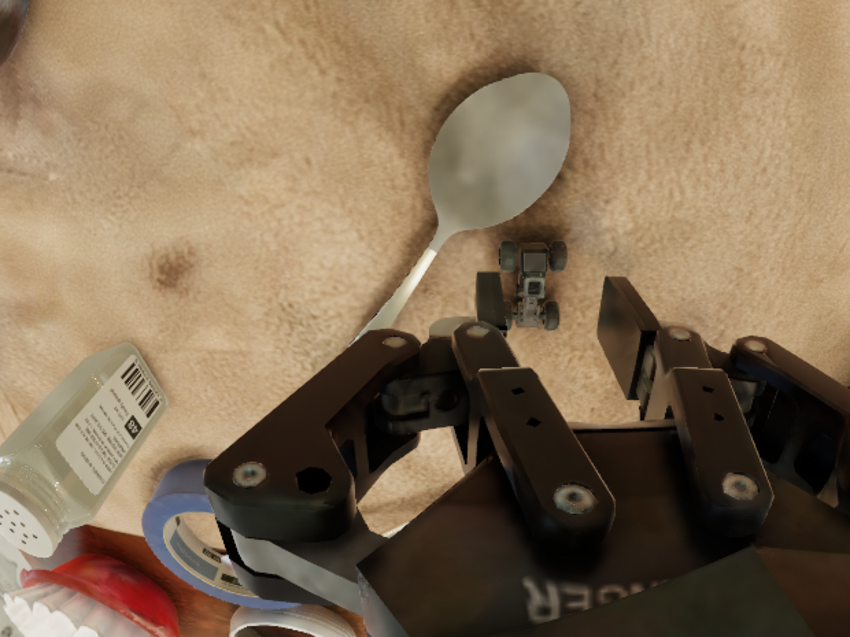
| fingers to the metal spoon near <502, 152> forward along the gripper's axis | 4.6 cm |
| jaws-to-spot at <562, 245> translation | 1.1 cm right, 0.5 cm up and 3.9 cm forward |
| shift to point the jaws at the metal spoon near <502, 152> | 1.2 cm left and 3.9 cm up |
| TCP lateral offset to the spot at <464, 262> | 2.6 cm left |
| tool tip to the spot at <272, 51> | 13.4 cm |
